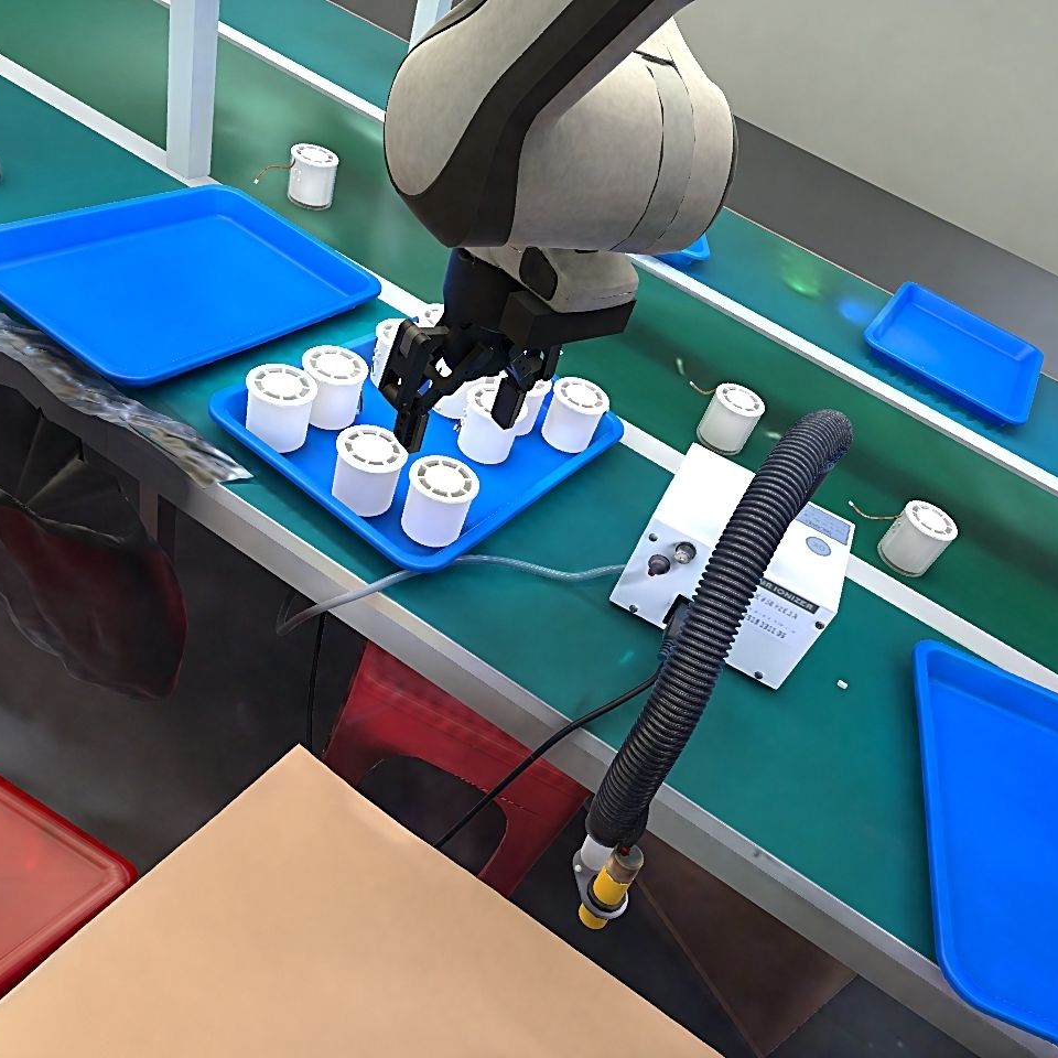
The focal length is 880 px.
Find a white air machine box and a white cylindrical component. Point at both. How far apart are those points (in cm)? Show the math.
White air machine box: at (762, 612), depth ~ 68.9 cm
White cylindrical component: at (436, 519), depth ~ 70.3 cm
Gap across the image ~ 26.6 cm
Depth gap = 70.3 - 68.9 = 1.4 cm
Distance = sqrt(gap across the image**2 + depth gap**2) = sqrt(26.6**2 + 1.4**2) = 26.6 cm
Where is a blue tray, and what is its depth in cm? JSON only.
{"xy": [184, 297], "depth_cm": 87.2}
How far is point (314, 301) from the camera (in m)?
0.94
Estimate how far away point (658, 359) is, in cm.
110.2
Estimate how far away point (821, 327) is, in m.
1.32
